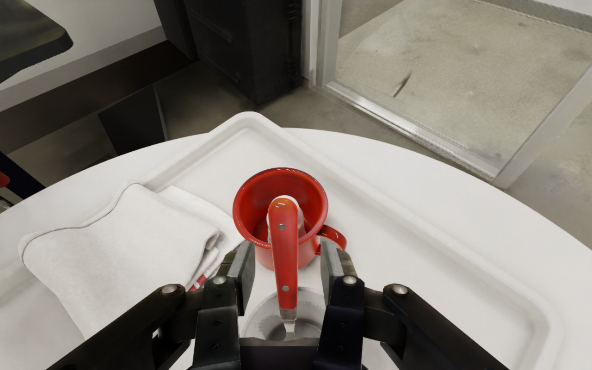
The spot at (344, 120) lies at roughly 156.1 centimetres from the camera.
The depth of the red handled utensil at pixel (283, 228) is 17.9 centimetres.
The camera sees the spot at (101, 280) at a depth of 27.6 centimetres.
The direct distance between the spot at (572, 109) and the red handled utensil at pixel (283, 228) works out to 116.2 centimetres.
In this photo, of the spot at (572, 109) and the spot at (61, 282), the one closer to the camera is the spot at (61, 282).
The estimated distance from the spot at (36, 304) to the spot at (344, 120) is 143.5 centimetres.
Between the spot at (225, 113) and the spot at (554, 269), the object deeper in the scene is the spot at (225, 113).
The camera is separated from the spot at (36, 304) by 31.2 centimetres.
